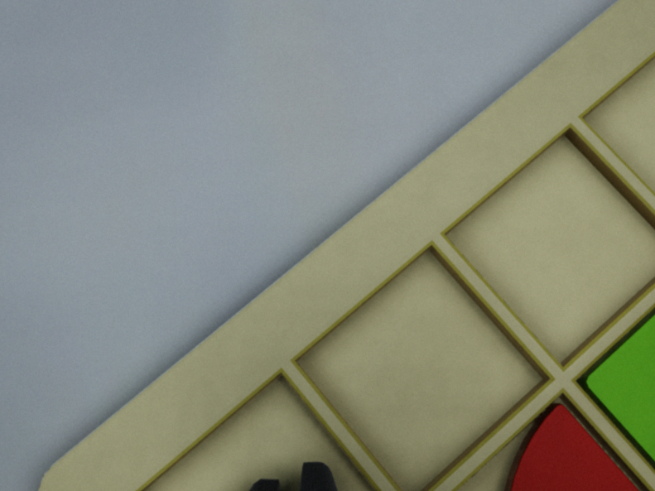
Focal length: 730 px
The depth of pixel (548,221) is 115 mm.
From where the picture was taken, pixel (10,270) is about 118 mm away.
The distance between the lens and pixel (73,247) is 119 mm.
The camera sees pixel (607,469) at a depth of 103 mm.
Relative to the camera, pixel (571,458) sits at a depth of 104 mm.
